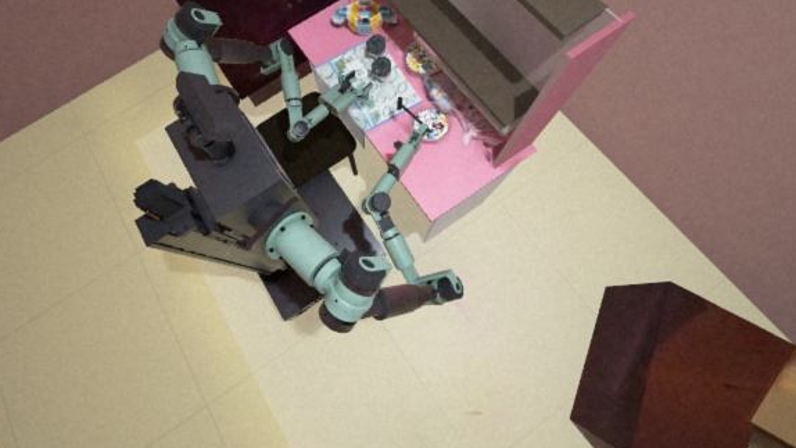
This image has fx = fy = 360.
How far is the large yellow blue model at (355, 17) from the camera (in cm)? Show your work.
Actual size ≈ 27.3 cm
Endpoints: (333, 17), (396, 17)
Apparent size = 396 - 333 = 63 px
Distance = focal length · actual size / apparent size = 360 · 27.3 / 63 = 156.0 cm
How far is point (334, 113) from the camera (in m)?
1.287
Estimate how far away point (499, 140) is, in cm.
130.8
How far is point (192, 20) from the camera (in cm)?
90.4
